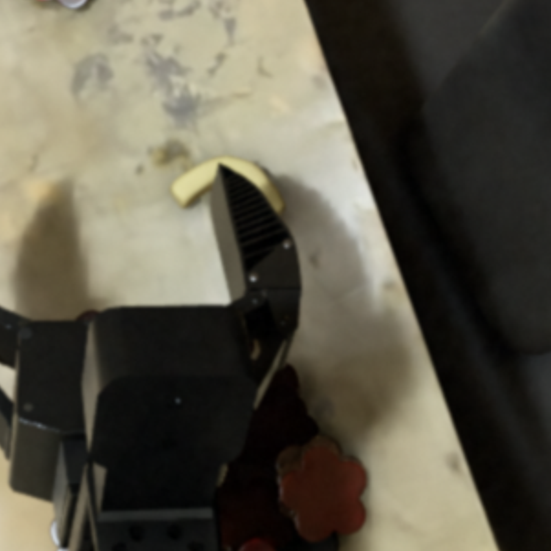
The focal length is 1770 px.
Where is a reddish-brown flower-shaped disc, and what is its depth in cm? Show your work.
Pixel: (330, 495)
Edge pixels: (323, 447), (323, 539)
Span in pixels = 539 − 447 = 92 px
Real span ≈ 4.1 cm
Depth = focal length × real span ÷ span in pixels = 1770 × 4.1 ÷ 92 = 78.9 cm
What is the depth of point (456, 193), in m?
1.094
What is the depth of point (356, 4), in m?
1.202
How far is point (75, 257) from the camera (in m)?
0.822
